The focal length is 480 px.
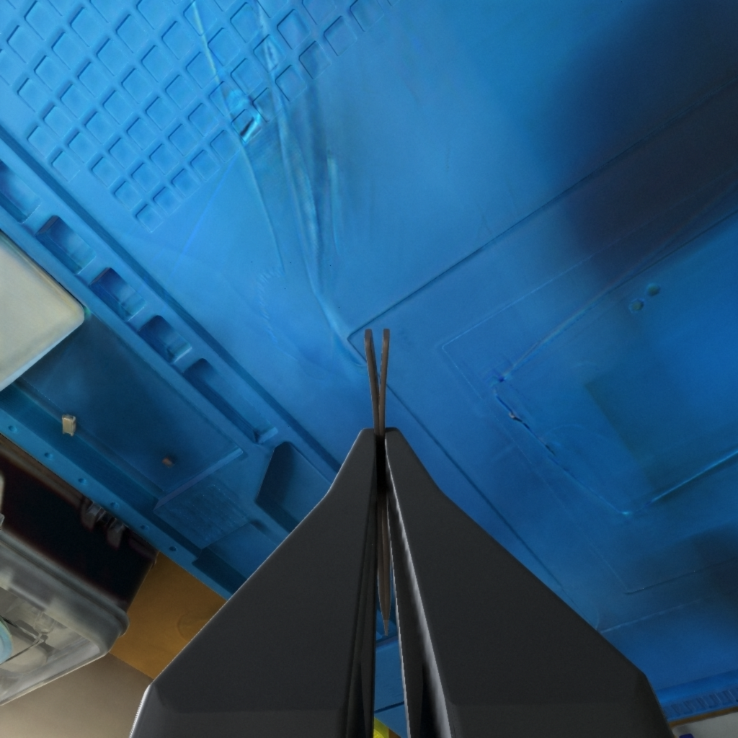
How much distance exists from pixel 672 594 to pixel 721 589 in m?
0.020

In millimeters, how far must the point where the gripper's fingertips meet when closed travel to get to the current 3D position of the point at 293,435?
62

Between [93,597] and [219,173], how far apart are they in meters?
0.154

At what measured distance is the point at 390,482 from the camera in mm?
92

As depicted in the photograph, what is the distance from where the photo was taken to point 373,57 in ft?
0.387

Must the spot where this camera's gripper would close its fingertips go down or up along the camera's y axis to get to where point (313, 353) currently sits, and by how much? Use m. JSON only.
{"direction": "up", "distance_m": 0.024}

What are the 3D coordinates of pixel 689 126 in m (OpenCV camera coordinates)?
(0.081, -0.061, 0.121)

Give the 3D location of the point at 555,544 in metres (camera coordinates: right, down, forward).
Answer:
(0.077, 0.073, 0.201)

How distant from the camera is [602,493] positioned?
0.184 meters

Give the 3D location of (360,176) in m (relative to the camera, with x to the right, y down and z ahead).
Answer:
(-0.002, -0.053, 0.132)

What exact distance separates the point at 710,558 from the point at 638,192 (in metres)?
0.158

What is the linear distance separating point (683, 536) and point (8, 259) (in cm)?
25.6

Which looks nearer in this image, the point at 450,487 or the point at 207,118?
the point at 207,118

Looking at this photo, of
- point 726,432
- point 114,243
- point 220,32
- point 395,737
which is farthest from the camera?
point 395,737

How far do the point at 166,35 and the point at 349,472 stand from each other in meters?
0.115

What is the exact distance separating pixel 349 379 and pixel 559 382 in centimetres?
7.0

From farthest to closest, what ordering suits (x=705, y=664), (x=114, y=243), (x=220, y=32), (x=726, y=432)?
(x=705, y=664)
(x=726, y=432)
(x=114, y=243)
(x=220, y=32)

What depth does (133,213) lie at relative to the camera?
0.464ft

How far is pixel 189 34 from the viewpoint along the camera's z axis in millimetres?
118

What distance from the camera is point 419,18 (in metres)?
0.113

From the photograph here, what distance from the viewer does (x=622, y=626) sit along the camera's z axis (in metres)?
0.224

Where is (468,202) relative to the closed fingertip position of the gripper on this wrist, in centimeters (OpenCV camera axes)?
(2.5, -6.5, 1.5)

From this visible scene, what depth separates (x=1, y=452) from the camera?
17.4cm

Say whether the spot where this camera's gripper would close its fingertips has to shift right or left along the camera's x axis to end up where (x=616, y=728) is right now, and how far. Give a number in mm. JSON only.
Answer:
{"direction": "right", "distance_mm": 18}

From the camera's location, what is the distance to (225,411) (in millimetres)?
172

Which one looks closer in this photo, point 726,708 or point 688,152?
point 688,152

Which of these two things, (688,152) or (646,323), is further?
(646,323)
